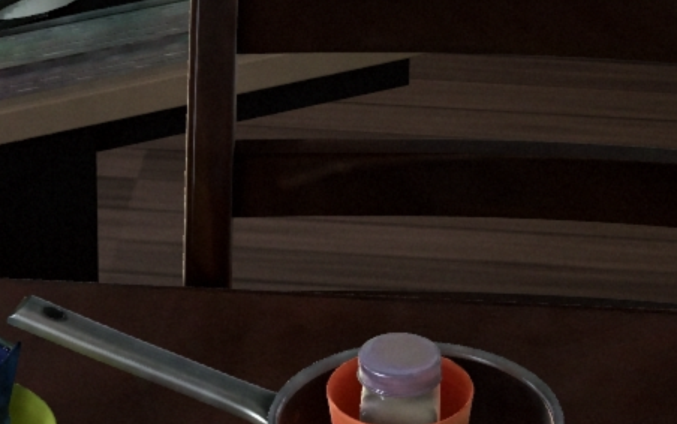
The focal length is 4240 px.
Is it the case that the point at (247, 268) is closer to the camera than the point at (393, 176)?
No
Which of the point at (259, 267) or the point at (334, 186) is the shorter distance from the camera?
The point at (334, 186)
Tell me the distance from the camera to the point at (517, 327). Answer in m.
2.43 meters
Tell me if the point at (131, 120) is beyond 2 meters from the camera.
Yes
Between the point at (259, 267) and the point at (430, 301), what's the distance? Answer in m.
1.48 meters
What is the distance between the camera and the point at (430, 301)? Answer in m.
2.46 meters
